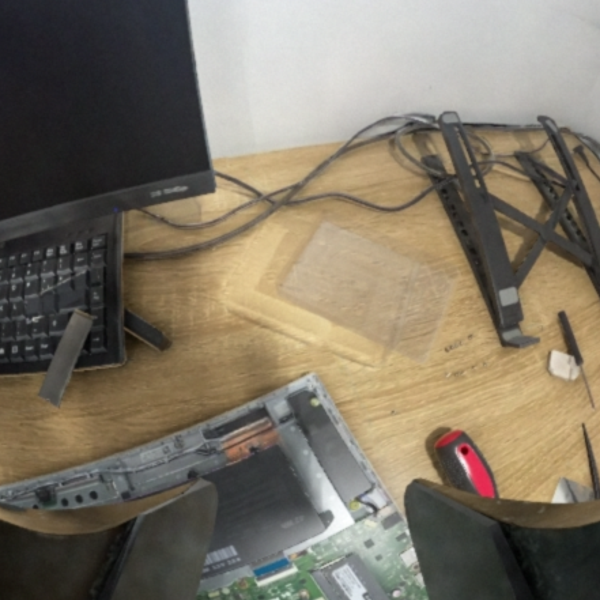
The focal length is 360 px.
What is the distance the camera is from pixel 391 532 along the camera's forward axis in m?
0.21

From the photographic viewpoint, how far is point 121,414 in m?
0.26

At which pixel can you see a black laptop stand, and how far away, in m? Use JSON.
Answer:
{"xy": [487, 244], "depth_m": 0.287}

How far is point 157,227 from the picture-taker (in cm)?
33.2

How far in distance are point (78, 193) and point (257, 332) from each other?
0.17m

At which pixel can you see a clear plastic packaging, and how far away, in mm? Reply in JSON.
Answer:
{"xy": [351, 268], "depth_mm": 315}

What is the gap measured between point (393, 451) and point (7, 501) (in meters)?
0.32

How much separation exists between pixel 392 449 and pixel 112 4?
0.33 metres

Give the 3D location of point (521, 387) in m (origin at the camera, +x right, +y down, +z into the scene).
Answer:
(0.187, 0.083, 0.267)

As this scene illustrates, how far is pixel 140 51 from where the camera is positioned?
0.14m

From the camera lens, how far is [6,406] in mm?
246

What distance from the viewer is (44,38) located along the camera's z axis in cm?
11.7

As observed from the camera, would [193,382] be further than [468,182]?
No

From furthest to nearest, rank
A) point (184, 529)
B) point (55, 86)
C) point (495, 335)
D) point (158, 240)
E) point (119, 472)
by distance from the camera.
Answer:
point (158, 240) > point (495, 335) > point (119, 472) > point (55, 86) > point (184, 529)

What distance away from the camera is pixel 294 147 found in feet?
1.26

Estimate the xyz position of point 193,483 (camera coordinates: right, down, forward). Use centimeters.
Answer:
(-3.2, 5.7, 9.9)

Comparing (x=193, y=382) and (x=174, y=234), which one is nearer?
(x=193, y=382)

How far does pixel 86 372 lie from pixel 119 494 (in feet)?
0.35

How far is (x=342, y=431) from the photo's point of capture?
0.818 ft
